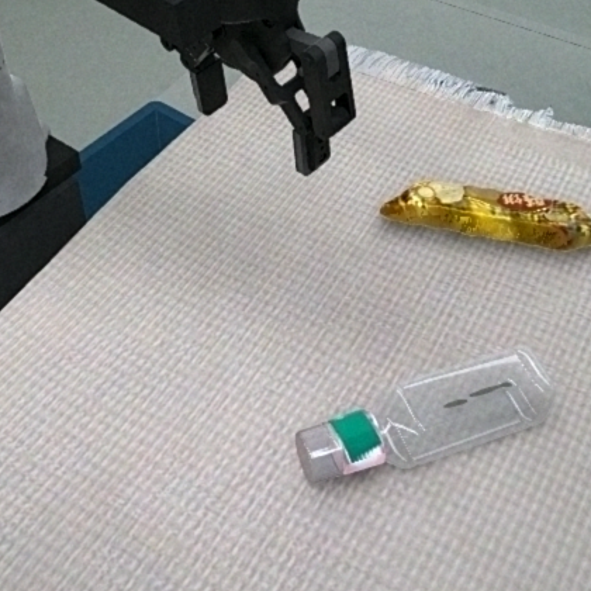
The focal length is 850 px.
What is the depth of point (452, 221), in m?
0.857
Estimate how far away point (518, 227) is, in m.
0.847
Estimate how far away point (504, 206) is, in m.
0.855
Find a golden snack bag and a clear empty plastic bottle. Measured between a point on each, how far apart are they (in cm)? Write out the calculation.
Golden snack bag: at (446, 206), depth ≈ 85.3 cm
Clear empty plastic bottle: at (496, 389), depth ≈ 67.7 cm
Offset across the image ≈ 14.6 cm
Depth offset = 85.3 - 67.7 = 17.6 cm
Straight-line distance = √(offset across the image² + depth offset²) = √(14.6² + 17.6²) = 22.9 cm
